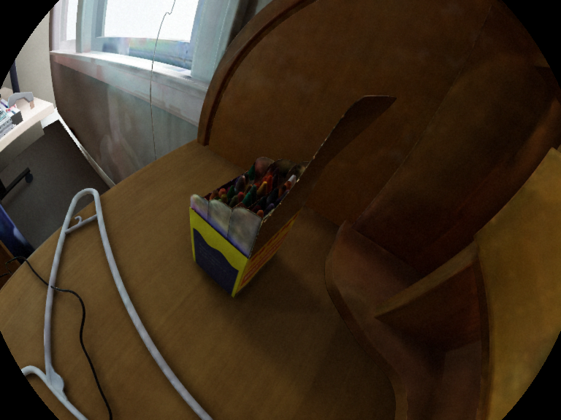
Next: pixel (212, 179) or the white clothes hanger at (138, 326), which is closer to the camera?
The white clothes hanger at (138, 326)
Would you say the yellow crayon box at (252, 237) or pixel (370, 185) is farther from the camera?
Pixel (370, 185)
please estimate depth for pixel (380, 410)
131 mm
What's the camera's distance to pixel (375, 401)?
139 mm
which is nearer, pixel (377, 176) or pixel (280, 211)
Pixel (280, 211)
Where along the depth axis is pixel (269, 378), counting from the camera?
142 mm
Measure the straight-line distance from the white clothes hanger at (138, 326) to pixel (370, 185).
281 mm
